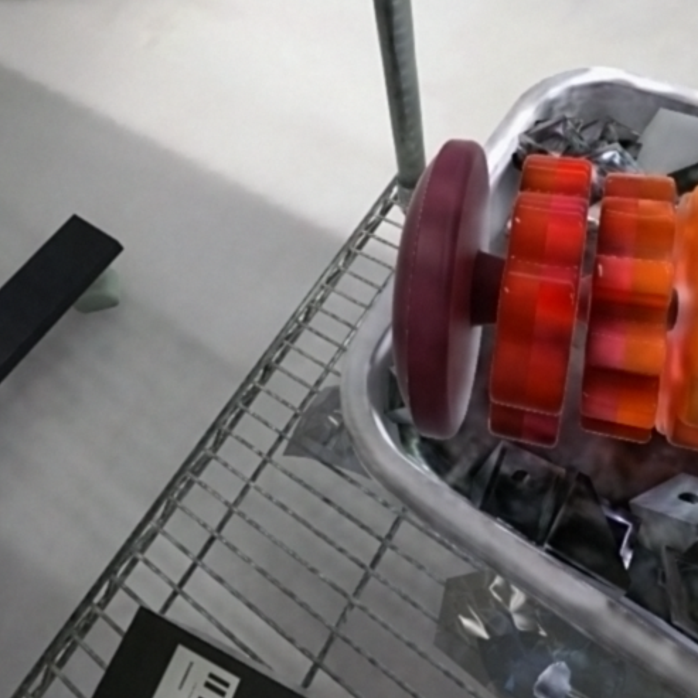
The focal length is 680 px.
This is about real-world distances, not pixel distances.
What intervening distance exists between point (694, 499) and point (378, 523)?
31.7 centimetres

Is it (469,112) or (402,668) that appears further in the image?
(469,112)

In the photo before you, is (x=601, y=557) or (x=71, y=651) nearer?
(x=601, y=557)

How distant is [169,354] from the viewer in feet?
2.36

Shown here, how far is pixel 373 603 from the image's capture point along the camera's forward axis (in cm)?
60.5

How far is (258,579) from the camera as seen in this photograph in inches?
24.61

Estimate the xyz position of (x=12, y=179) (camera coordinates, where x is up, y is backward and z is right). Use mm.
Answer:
(224, -849, -437)

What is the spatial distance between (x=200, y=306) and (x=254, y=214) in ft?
0.41

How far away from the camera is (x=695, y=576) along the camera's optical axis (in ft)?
1.14

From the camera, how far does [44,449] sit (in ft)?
2.29

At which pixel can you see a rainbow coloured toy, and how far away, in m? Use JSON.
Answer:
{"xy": [424, 337], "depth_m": 0.294}

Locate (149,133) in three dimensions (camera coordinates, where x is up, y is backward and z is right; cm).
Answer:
(28.5, -84.6, -26.2)

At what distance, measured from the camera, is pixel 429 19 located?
85.7 cm

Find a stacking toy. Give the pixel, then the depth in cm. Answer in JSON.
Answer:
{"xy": [527, 312], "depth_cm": 28.1}

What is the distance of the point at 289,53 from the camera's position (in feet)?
2.85

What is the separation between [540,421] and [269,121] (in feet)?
2.06

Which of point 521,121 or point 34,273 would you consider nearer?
point 521,121

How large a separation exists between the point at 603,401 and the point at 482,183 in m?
0.12

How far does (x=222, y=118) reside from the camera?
83.9 centimetres
